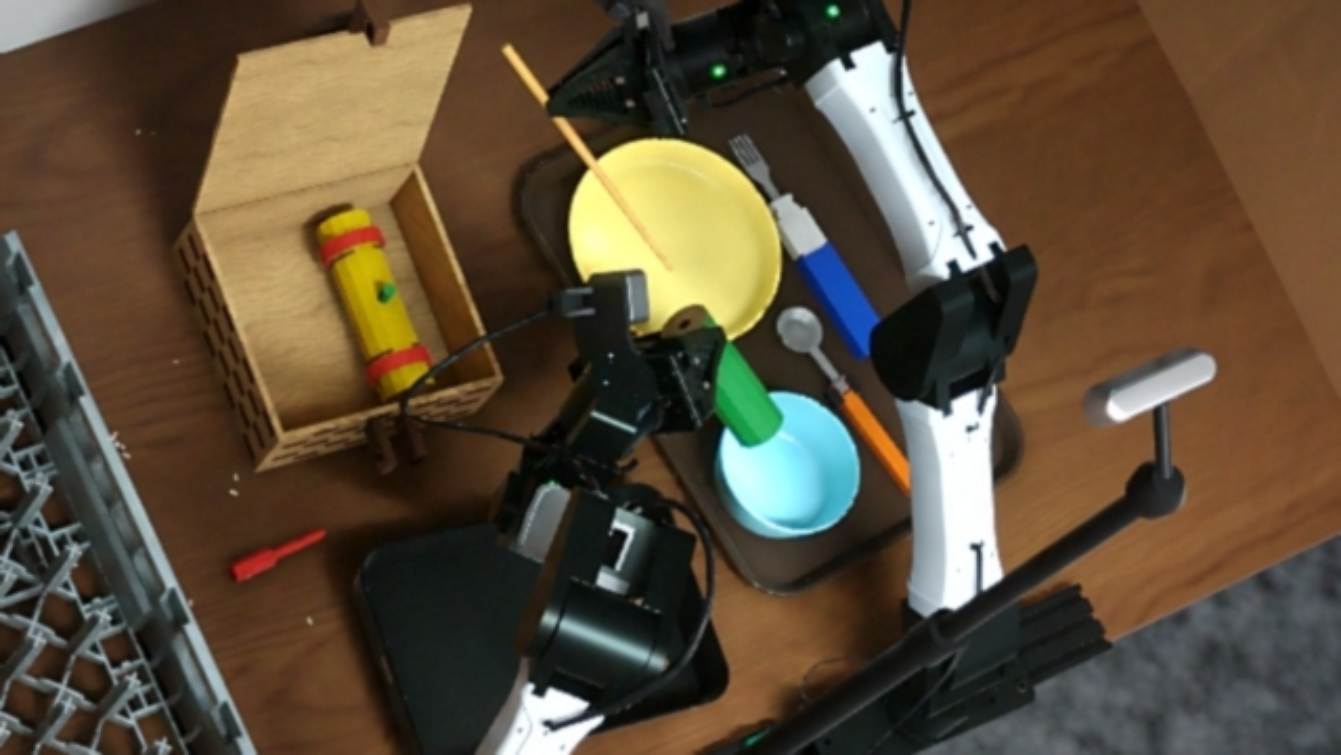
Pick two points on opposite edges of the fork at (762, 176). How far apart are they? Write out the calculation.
True span ≈ 11.5 cm
Opposite edges: (737, 137), (810, 251)
Span in pixels = √((810 − 737)² + (251 − 137)²) = 135 px
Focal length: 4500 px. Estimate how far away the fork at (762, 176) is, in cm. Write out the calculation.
Distance = focal length × true span ÷ span in pixels = 4500 × 11.5 ÷ 135 = 383.3 cm
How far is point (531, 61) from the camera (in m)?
3.686
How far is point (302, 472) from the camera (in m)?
3.475
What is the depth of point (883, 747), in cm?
352.0
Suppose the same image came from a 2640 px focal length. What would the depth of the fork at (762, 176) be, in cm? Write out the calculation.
Distance = focal length × true span ÷ span in pixels = 2640 × 11.5 ÷ 135 = 224.9 cm
